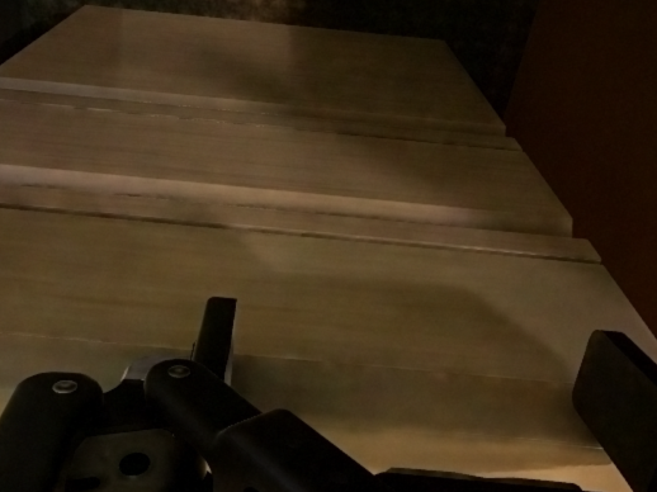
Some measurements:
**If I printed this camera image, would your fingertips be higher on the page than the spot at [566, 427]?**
yes

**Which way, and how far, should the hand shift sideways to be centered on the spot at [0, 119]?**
left by 0.21 metres

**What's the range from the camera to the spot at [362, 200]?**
0.35 metres

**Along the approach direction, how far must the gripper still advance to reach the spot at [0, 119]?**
0.25 metres

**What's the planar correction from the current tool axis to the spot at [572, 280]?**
right by 0.10 metres / down by 0.04 metres

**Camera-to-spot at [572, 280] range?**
0.30 metres

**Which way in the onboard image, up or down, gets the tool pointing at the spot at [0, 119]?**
up

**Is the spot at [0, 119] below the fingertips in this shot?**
no

